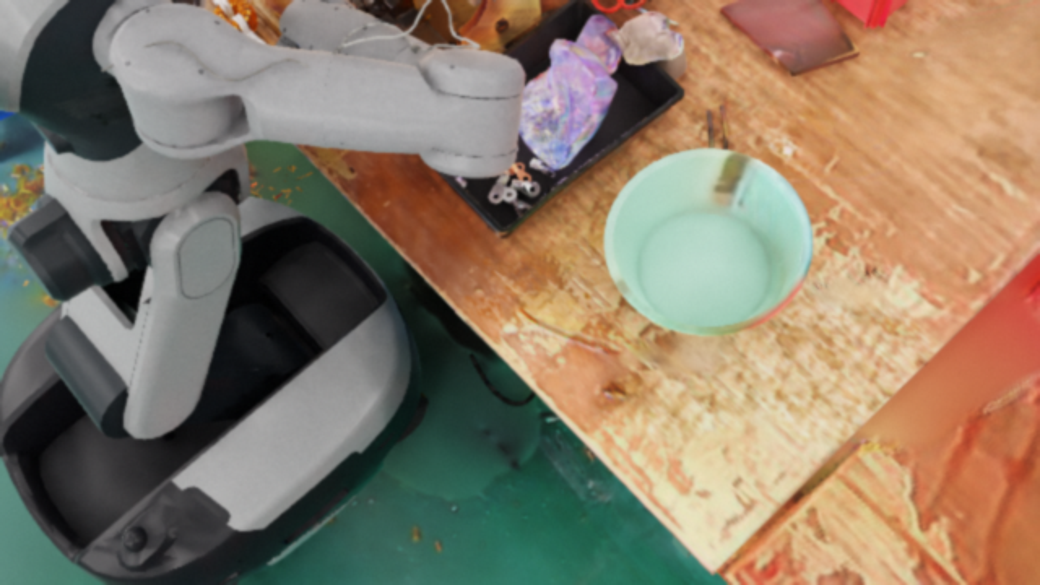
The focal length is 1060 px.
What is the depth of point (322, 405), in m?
1.850
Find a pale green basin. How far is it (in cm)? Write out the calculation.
Location: (733, 226)
Endpoints: (604, 242), (812, 242)
Apparent size = 812 − 604 = 208 px
Actual size ≈ 27.4 cm
Depth = focal length × actual size ÷ apparent size = 1060 × 27.4 ÷ 208 = 139.6 cm
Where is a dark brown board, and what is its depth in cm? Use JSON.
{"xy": [818, 39], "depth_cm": 162.9}
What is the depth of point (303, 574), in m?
2.096
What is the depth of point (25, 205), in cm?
248.0
